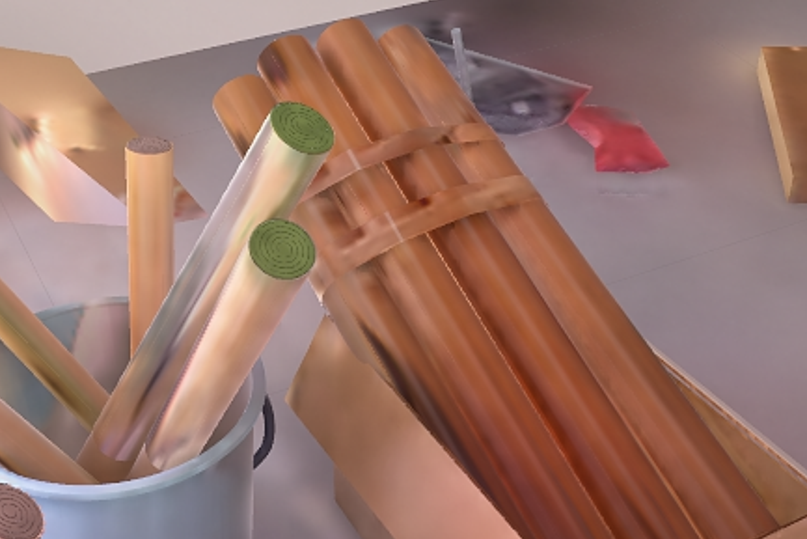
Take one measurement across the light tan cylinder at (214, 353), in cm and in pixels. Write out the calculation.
Physical size: about 6.0 cm
Endpoints: (194, 343), (249, 371)
Size in pixels = sqrt((249 - 194)^2 + (371 - 343)^2) = 62 px
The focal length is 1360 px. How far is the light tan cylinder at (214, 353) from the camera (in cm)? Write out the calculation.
Distance = focal length * physical size / size in pixels = 1360 * 6.0 / 62 = 131.6 cm
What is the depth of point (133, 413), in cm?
153.5
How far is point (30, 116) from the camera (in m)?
2.18
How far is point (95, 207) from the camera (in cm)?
208.4
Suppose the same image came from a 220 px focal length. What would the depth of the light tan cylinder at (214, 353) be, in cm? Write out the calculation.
Distance = focal length * physical size / size in pixels = 220 * 6.0 / 62 = 21.3 cm
